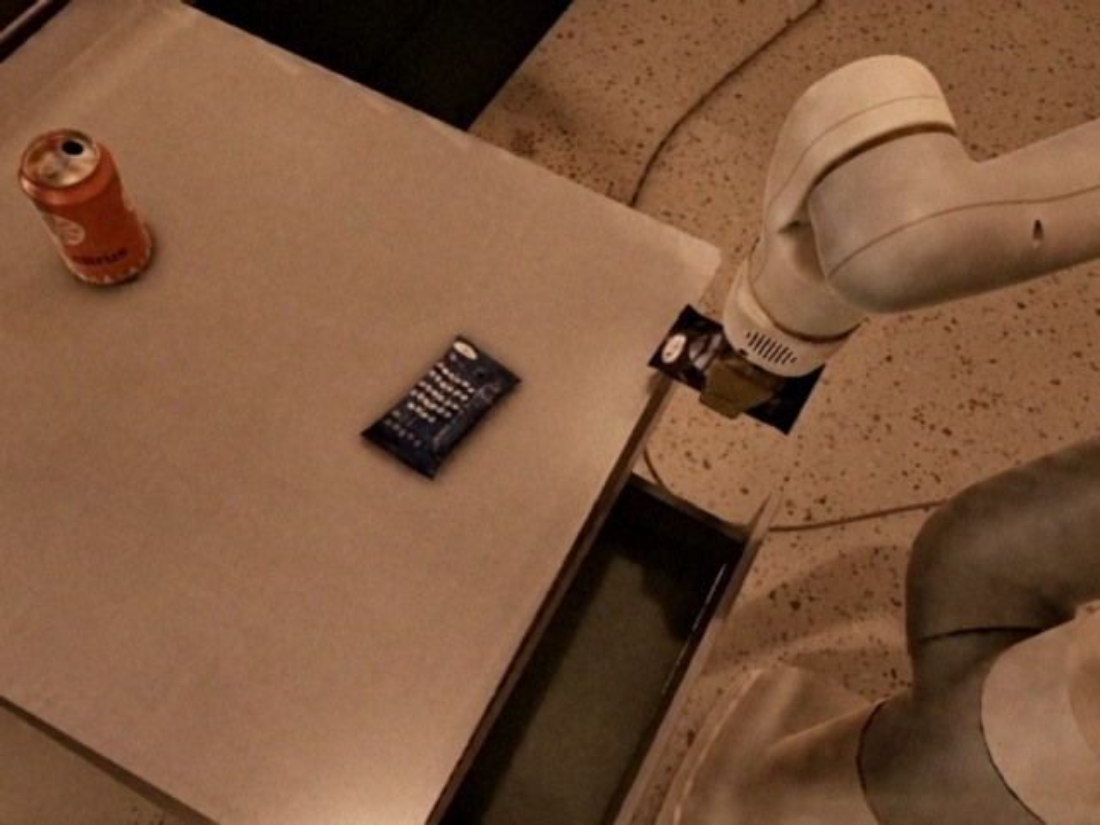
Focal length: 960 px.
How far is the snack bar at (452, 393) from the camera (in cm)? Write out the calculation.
Real span ≈ 11.6 cm
Edge pixels: (395, 457), (487, 355)
Span in pixels = √((487 - 395)² + (457 - 355)²) = 137 px
Distance = focal length × real span / span in pixels = 960 × 11.6 / 137 = 81.3 cm
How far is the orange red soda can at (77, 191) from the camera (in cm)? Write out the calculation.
Real span ≈ 12.6 cm
Edge pixels: (43, 134), (129, 276)
Span in pixels = √((129 - 43)² + (276 - 134)²) = 166 px
Distance = focal length × real span / span in pixels = 960 × 12.6 / 166 = 72.9 cm
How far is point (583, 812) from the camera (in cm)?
111.6
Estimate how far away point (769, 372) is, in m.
0.63
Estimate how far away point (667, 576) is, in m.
1.26
